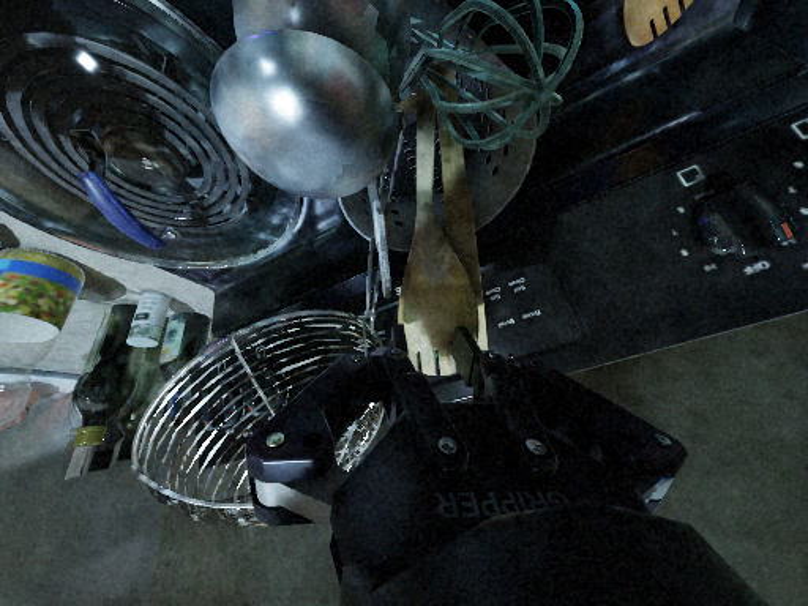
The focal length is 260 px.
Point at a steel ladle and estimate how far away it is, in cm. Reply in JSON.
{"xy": [281, 120], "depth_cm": 7.6}
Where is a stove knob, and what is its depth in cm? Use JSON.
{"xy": [725, 216], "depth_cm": 19.1}
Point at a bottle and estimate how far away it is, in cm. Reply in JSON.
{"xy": [93, 403], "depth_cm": 43.1}
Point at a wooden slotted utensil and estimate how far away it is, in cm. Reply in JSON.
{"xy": [430, 310], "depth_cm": 18.7}
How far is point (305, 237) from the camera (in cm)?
39.7
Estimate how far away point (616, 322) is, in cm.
21.4
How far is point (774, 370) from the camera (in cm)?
24.4
